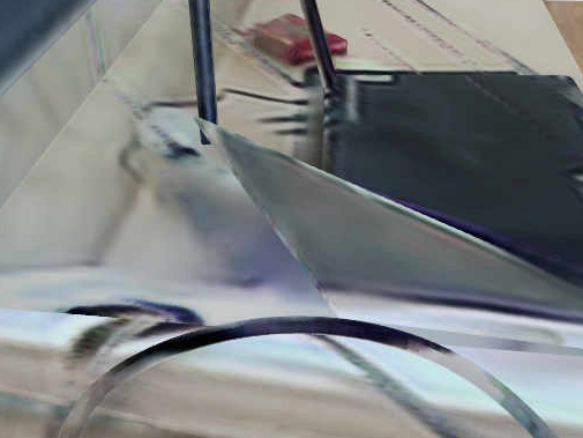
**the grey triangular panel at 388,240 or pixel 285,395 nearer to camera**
pixel 285,395

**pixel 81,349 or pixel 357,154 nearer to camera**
pixel 81,349

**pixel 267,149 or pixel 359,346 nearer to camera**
pixel 359,346

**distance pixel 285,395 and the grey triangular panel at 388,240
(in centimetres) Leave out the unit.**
17.5

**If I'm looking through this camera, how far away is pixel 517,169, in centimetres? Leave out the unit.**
48.6

